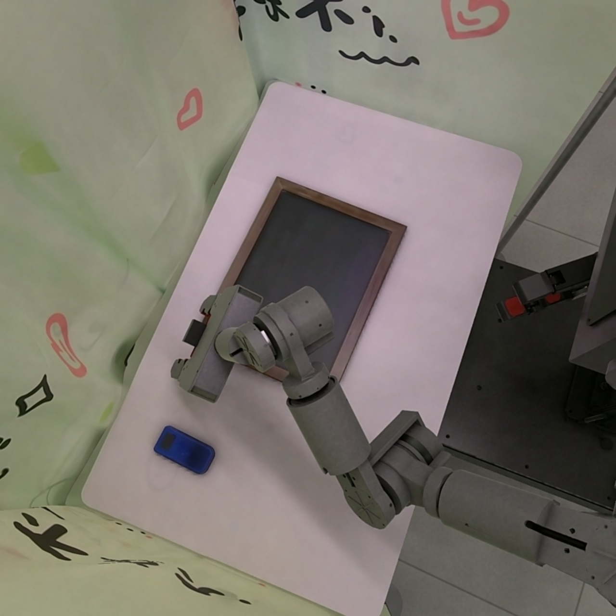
Relative to the spot at x=462, y=453, how far back does the spot at x=499, y=477 sit? Reply in plain English.
Subtracting the depth of the spot at x=462, y=453 from that of the spot at x=499, y=477 gives 0.34 m.
Between the spot at x=509, y=243 and the spot at x=365, y=279, which is at greater depth? Reply in plain English.
When the spot at x=509, y=243 and the spot at x=365, y=279 are compared by camera distance, the farther is the spot at x=509, y=243.
Next, the distance between the blue chalkboard eraser at x=196, y=461 and the spot at x=577, y=128. Reply in plain English.
From the blue chalkboard eraser at x=196, y=461 to the spot at x=577, y=128 it is 1.83 m.
In this photo, does the blue chalkboard eraser at x=196, y=461 lie less than 1.5 m from the point the shot was taken from? Reply YES or NO.
YES
Depth of the spot at x=407, y=381 from the viewer? Reply in plain English.
The spot at x=407, y=381 lies at roughly 1.14 m from the camera.
Is the spot at x=448, y=372 less than 0.5 m away from where the picture was taken? Reply YES or NO.
NO
how far away is the spot at x=577, y=128 from the camera in this shot
Reply in plain English.
Relative to the camera, the spot at x=577, y=128 sits at a depth of 2.11 m.
How far is the spot at x=407, y=381 located from the spot at x=462, y=453? Reply in plain English.
Measured in 3D, the distance from the spot at x=407, y=381 to the spot at x=462, y=453 is 0.42 m.
